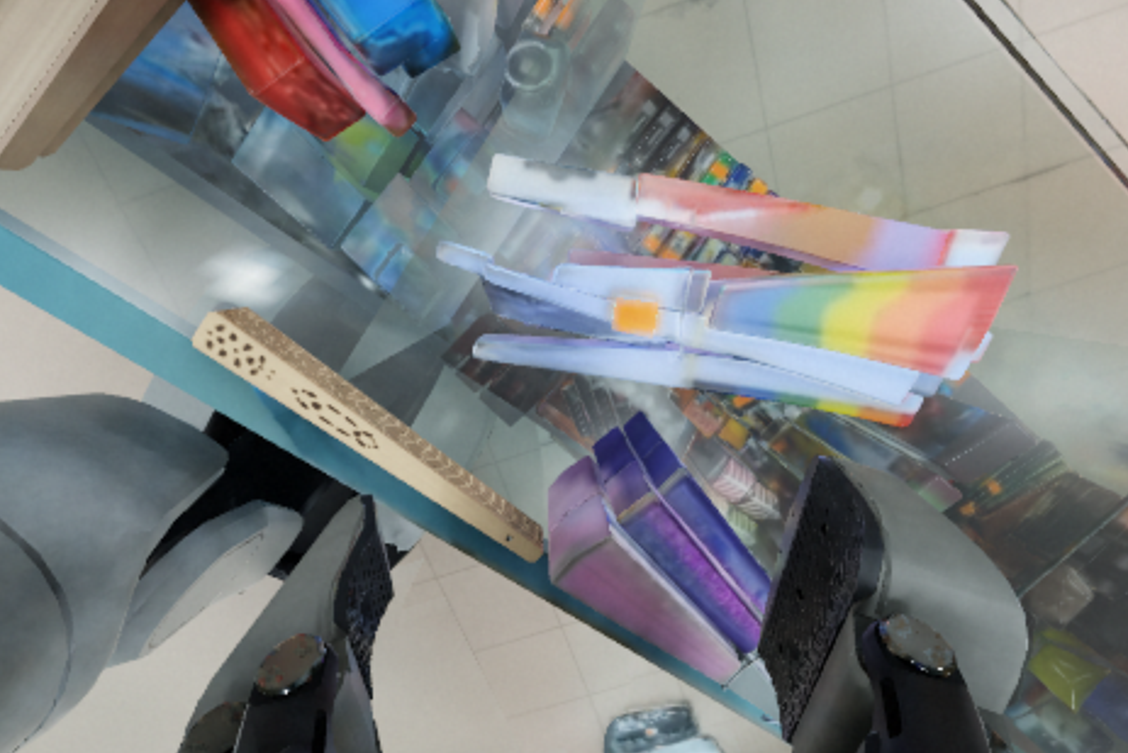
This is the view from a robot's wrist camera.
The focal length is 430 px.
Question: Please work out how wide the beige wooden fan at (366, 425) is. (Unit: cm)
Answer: about 2.6 centimetres

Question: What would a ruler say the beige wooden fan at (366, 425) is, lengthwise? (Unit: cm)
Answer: about 20.2 centimetres

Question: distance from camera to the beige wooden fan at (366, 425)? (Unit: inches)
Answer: about 8.5 inches

